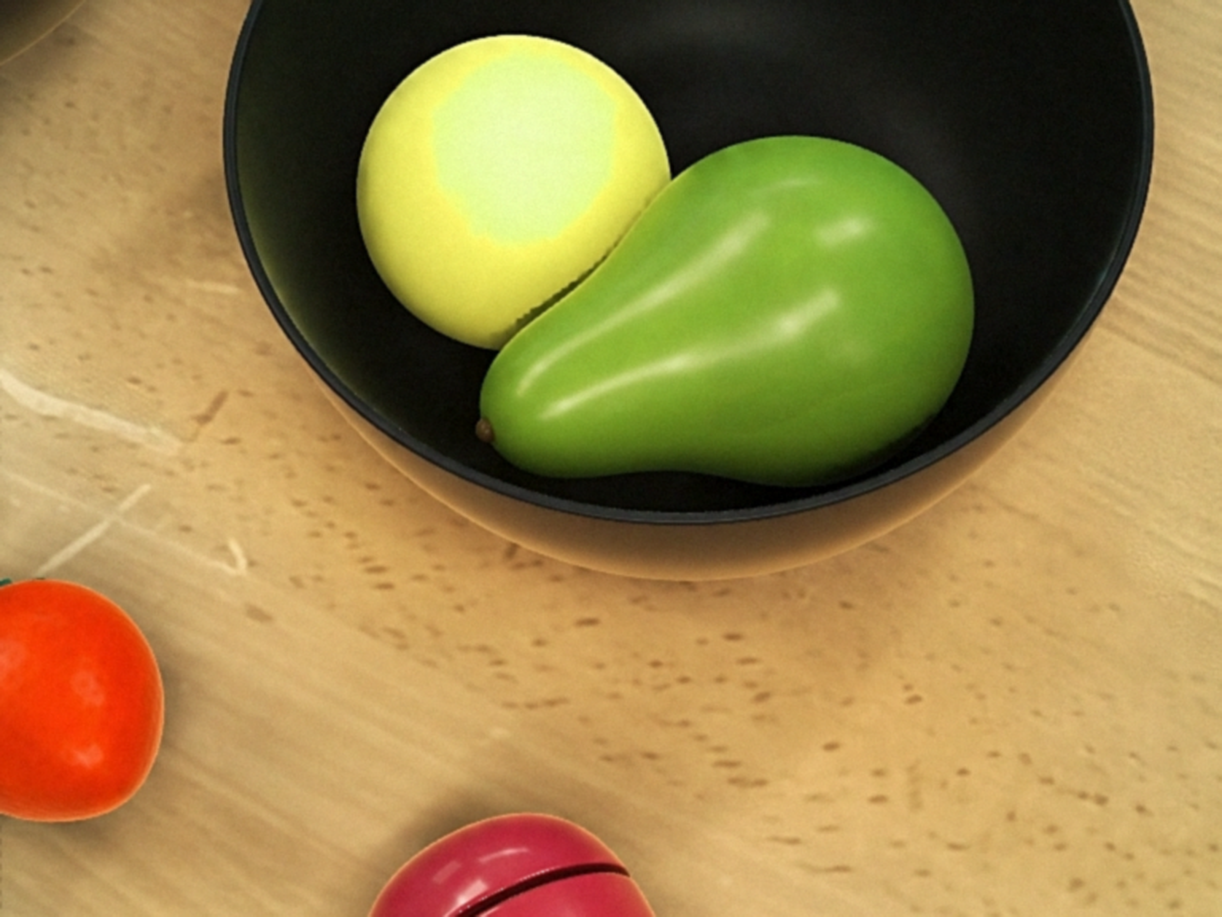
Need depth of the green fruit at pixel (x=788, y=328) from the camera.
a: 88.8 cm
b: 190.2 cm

a

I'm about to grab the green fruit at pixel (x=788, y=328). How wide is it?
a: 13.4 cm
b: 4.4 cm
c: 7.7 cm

c

